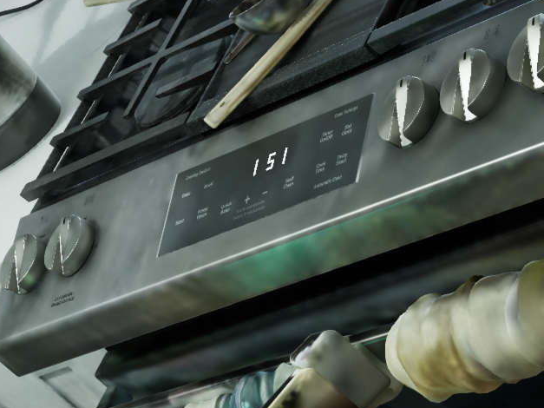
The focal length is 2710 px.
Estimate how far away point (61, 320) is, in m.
2.334
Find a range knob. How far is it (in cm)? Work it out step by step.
Pixel: (470, 90)
Endpoints: (454, 117), (491, 55)
Apparent size = sqrt((491 - 454)^2 + (117 - 55)^2) = 72 px
Real size: about 5.2 cm
Depth = focal length * real size / apparent size = 2710 * 5.2 / 72 = 195.7 cm
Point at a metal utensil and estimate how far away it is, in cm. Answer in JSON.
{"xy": [264, 5], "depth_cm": 222.0}
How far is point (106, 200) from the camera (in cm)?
236.3
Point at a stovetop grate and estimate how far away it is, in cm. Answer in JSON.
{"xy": [94, 92], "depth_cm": 253.2}
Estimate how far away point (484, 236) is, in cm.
208.4
